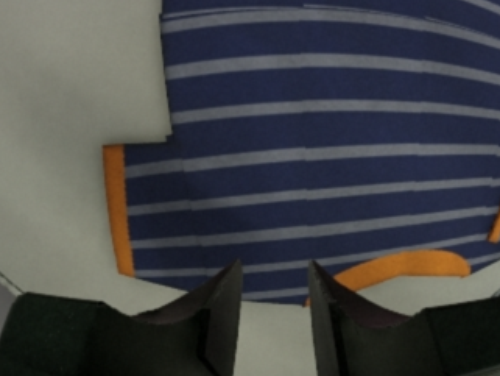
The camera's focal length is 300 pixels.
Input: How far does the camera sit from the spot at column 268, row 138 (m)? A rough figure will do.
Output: 0.16 m
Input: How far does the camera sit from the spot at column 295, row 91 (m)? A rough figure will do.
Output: 0.15 m
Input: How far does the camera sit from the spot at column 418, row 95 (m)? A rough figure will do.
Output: 0.16 m
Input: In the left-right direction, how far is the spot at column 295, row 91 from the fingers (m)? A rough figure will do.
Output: right by 0.01 m
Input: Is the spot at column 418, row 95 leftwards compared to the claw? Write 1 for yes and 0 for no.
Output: 0
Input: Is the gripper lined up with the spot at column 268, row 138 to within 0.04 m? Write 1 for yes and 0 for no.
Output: 1
